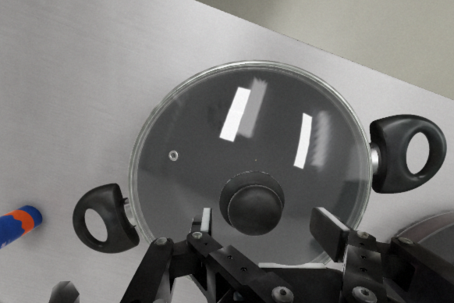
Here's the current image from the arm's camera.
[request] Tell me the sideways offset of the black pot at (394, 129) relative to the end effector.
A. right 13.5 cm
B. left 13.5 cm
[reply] A
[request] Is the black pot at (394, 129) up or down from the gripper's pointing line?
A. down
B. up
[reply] B
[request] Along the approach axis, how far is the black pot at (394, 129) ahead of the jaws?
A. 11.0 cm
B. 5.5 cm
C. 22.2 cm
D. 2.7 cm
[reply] B
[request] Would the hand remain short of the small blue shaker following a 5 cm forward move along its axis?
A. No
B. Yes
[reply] B
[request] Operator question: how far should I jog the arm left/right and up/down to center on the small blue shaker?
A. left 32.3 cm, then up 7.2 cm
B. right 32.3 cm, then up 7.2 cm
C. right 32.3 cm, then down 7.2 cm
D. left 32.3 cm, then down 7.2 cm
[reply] D
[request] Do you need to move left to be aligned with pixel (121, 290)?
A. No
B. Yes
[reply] B
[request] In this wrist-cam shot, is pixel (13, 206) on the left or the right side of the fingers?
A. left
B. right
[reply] A
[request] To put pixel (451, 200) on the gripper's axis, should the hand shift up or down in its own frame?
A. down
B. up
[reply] A
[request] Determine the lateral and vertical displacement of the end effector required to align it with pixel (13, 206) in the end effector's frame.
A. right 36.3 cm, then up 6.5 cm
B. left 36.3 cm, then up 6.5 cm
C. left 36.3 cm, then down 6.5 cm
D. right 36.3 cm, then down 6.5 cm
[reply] C
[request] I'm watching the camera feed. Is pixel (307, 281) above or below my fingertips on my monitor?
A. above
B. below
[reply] B
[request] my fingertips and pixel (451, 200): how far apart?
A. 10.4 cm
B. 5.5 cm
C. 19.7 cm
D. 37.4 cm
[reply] D
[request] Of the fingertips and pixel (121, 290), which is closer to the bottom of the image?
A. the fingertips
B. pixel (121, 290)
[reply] B
